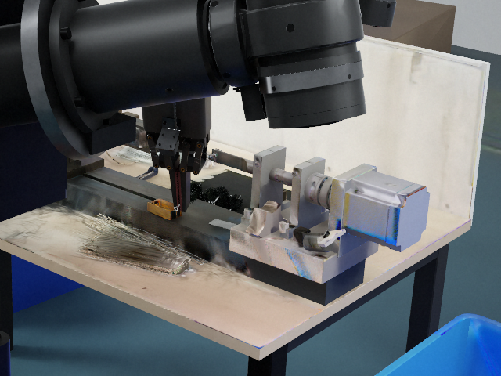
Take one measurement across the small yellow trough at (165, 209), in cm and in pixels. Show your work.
Real span: about 5.9 cm
Endpoints: (148, 202), (181, 216)
Span in pixels = sqrt((181 - 148)^2 + (216 - 202)^2) = 36 px
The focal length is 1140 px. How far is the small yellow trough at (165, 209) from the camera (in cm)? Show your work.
Distance = focal length * real span / span in pixels = 1140 * 5.9 / 36 = 186.8 cm
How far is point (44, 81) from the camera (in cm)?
92.9
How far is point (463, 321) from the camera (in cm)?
179.5
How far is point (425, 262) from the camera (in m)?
1.888
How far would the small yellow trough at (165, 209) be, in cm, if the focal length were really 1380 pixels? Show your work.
Distance = focal length * real span / span in pixels = 1380 * 5.9 / 36 = 226.2 cm
